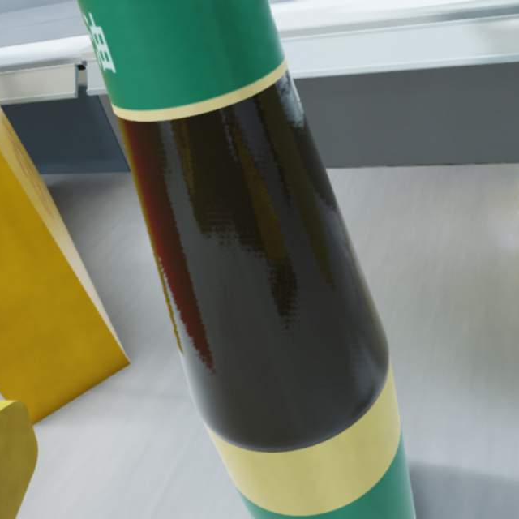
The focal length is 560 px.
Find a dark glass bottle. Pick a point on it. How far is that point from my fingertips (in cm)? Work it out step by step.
Where the fingertips would meet: at (301, 431), depth ≈ 9.4 cm
Dark glass bottle: at (332, 452), depth ≈ 15.4 cm
Ahead = object depth − fingertip depth = 15.4 − 9.4 = 6.0 cm
Right of the fingertips ≈ 0.7 cm
Down from the fingertips ≈ 2.4 cm
Straight-line distance = √(ahead² + right² + down²) = √(6.0² + 0.7² + 2.4²) = 6.5 cm
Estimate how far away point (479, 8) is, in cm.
39.5
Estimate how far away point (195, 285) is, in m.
0.126
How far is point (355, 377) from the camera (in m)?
0.147
